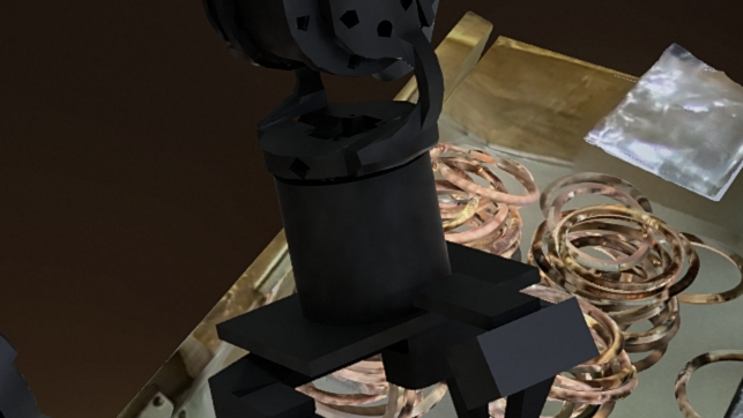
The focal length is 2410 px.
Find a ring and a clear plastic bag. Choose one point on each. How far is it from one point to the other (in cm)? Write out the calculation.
Ring: pixel (586, 211), depth ≈ 105.0 cm
Clear plastic bag: pixel (667, 133), depth ≈ 114.2 cm
Gap in the image plane ≈ 6.3 cm
Depth gap = 114.2 − 105.0 = 9.2 cm
Distance = √(gap in the image plane² + depth gap²) = √(6.3² + 9.2²) = 11.2 cm
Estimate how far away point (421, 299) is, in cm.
83.8
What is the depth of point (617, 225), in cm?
107.4
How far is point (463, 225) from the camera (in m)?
1.129
